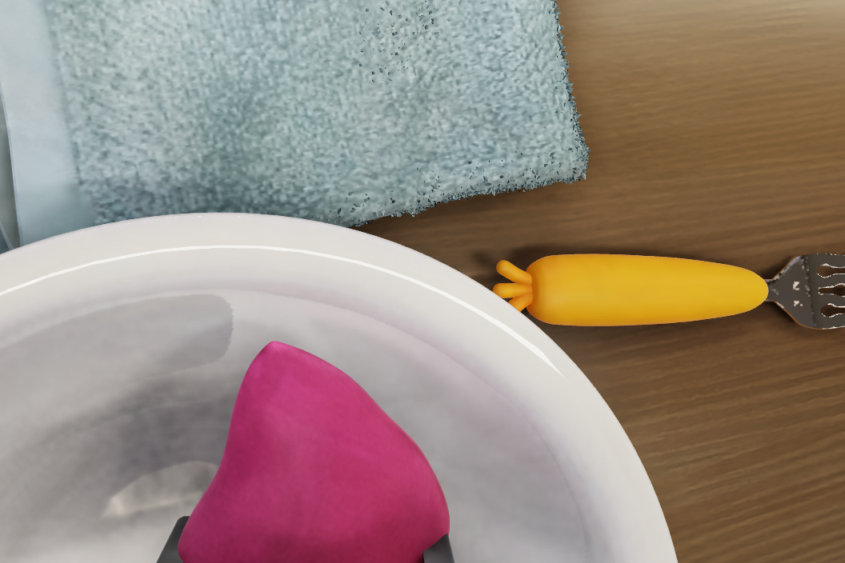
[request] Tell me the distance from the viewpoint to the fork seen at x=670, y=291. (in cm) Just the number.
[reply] 24.3
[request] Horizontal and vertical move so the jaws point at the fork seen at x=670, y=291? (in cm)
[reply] right 10.5, then up 5.1
